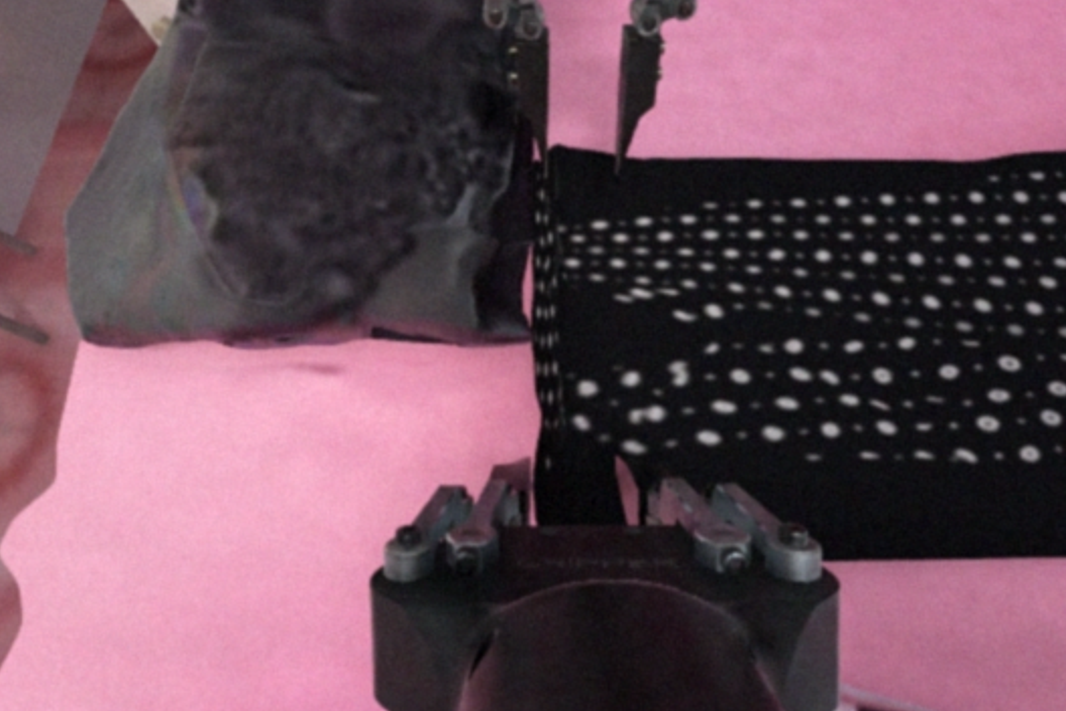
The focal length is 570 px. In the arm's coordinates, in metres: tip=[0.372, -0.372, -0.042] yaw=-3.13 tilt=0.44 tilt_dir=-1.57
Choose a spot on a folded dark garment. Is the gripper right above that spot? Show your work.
Folded dark garment: at (416, 277)
Where the gripper would land: (569, 473)
Gap right in the image ≈ -0.072 m
Gap up in the image ≈ 0.089 m
Image right, in the arm's axes = (cos(yaw), sin(yaw)) = (cos(-3.13), sin(-3.13)) = (-1.000, -0.012)
Image up, in the arm's axes = (-sin(yaw), cos(yaw)) = (0.012, -1.000)
Move = gap right × image right + gap up × image up = -0.072 × (-1.000, -0.012) + 0.089 × (0.012, -1.000) = (0.073, -0.088) m
Goal = tip + move = (0.372, -0.372) + (0.073, -0.088) = (0.445, -0.460) m
Length of the move = √(0.073² + (-0.088)²) = 0.114 m
Lined up (within 0.02 m)? 0.114 ≥ 0.02, so no
